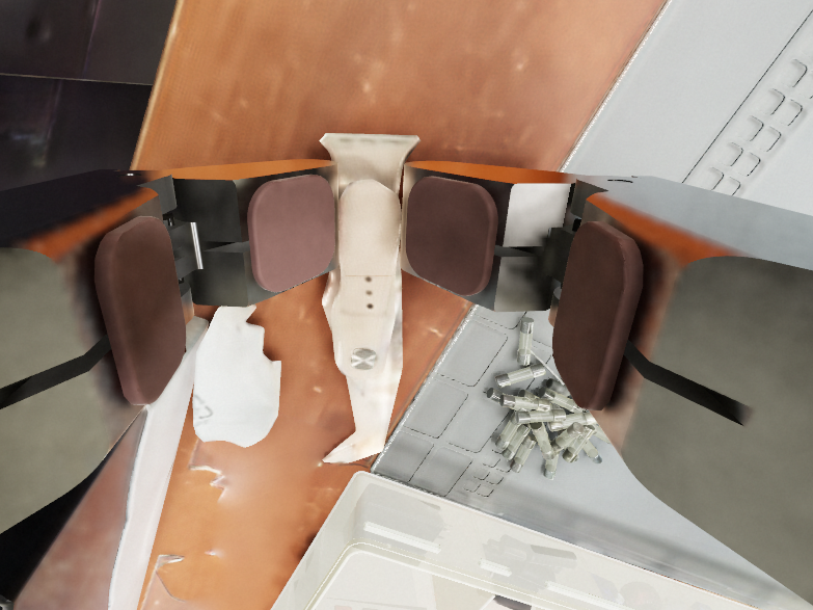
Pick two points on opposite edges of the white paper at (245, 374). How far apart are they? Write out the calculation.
Physical span ≈ 3.4 cm
Edges: (195, 372), (280, 377)
Span in the image = √((280 - 195)² + (377 - 372)²) = 85 px
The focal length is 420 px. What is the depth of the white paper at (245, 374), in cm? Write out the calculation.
Distance = focal length × physical span / span in the image = 420 × 3.4 / 85 = 16.8 cm
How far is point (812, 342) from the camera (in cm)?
4.2
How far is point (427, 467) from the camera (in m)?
0.204
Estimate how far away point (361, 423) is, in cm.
19.1
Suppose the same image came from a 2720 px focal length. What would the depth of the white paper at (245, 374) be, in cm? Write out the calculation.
Distance = focal length × physical span / span in the image = 2720 × 3.4 / 85 = 108.8 cm
